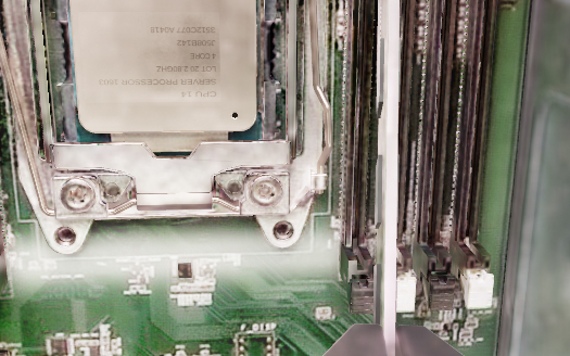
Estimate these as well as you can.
**I need to know if the point at x=439, y=182 is closer than 20 in to the camera.
1) No
2) Yes**
2) Yes

**I need to know if the memory module at pixel x=392, y=66 is closer than 9.1 in to the camera.
1) Yes
2) No**
1) Yes

**I need to know if the point at x=141, y=143 is closer than 20 in to the camera.
1) No
2) Yes**
2) Yes

**I need to know if the point at x=344, y=323 is closer than 20 in to the camera.
1) No
2) Yes**
2) Yes

**I need to know if the point at x=293, y=195 is closer than 10 in to the camera.
1) No
2) Yes**
2) Yes

**I need to know if the point at x=298, y=65 is closer than 4 in to the camera.
1) No
2) Yes**
1) No

**Give me the depth of the point at x=391, y=181.
1) 6 in
2) 4 in
3) 2 in
4) 3 in**
2) 4 in

**From the point at x=496, y=318, how far is the memory module at pixel x=392, y=66?
1) 5 in
2) 10 in
3) 3 in**
1) 5 in

